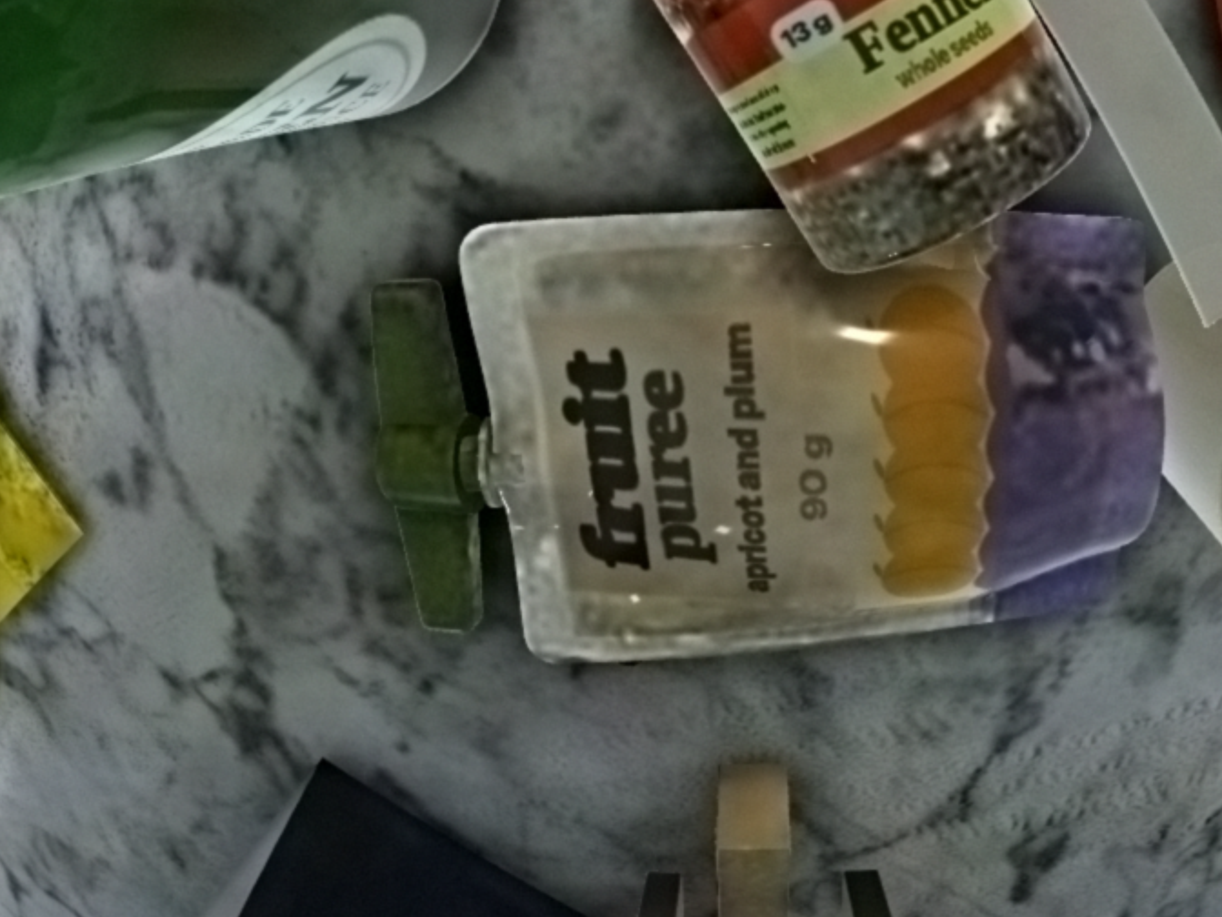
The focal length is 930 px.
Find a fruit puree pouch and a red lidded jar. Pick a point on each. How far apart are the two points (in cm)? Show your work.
Fruit puree pouch: at (833, 486), depth ≈ 14.0 cm
Red lidded jar: at (848, 2), depth ≈ 9.6 cm
Gap across the image ≈ 5.5 cm
Depth gap = 14.0 − 9.6 = 4.4 cm
Straight-line distance = √(gap across the image² + depth gap²) = √(5.5² + 4.4²) = 7.0 cm
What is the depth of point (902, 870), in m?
0.210
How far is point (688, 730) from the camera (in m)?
0.191
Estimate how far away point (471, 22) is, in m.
0.123
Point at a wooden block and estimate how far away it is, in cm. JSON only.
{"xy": [757, 794], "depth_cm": 18.5}
